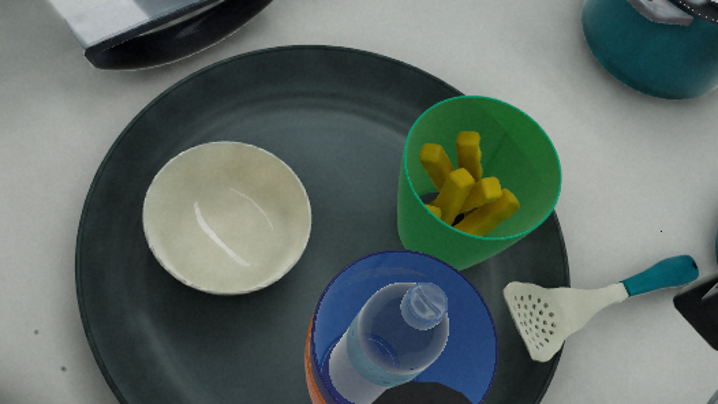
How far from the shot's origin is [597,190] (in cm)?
51.7

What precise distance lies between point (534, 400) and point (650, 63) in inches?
9.09

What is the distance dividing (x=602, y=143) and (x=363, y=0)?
175 mm

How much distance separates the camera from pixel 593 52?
0.56 metres

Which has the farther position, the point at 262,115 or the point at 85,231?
the point at 262,115

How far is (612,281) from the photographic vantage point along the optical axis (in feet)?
1.62

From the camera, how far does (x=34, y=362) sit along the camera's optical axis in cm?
41.7

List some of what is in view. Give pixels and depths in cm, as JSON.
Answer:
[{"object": "spatula", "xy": [568, 310], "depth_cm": 43.7}, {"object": "white bowl", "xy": [249, 204], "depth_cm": 45.7}, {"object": "toy fry", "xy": [436, 165], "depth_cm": 43.9}, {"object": "teal pot", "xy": [643, 27], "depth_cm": 51.1}]

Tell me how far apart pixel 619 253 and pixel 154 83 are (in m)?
0.29

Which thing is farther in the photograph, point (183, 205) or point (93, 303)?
point (183, 205)

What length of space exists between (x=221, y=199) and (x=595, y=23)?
0.873 feet

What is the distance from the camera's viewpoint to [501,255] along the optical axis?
47.7 cm

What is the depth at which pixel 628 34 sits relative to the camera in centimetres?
52.3

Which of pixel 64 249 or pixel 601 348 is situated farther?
pixel 601 348

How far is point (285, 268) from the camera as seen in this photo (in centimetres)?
41.8

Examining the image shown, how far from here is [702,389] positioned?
0.47 m

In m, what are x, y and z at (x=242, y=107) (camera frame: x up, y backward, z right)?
(0.054, -0.486, -0.066)

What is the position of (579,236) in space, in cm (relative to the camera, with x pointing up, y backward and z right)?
(-2.0, -50.1, 12.8)
